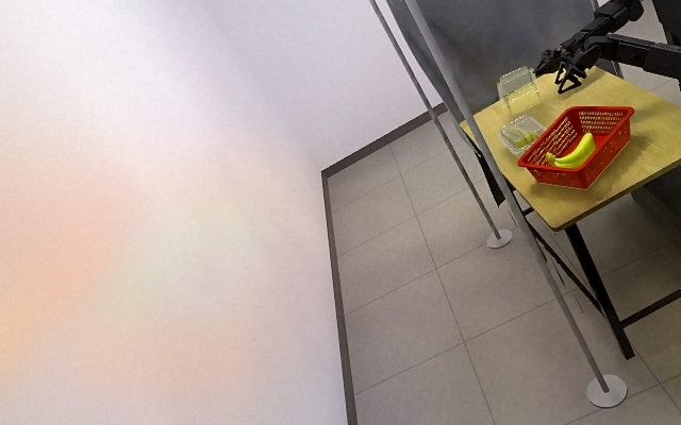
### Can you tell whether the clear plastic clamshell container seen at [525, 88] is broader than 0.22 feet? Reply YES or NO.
YES.

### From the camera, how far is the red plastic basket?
6.3 feet.

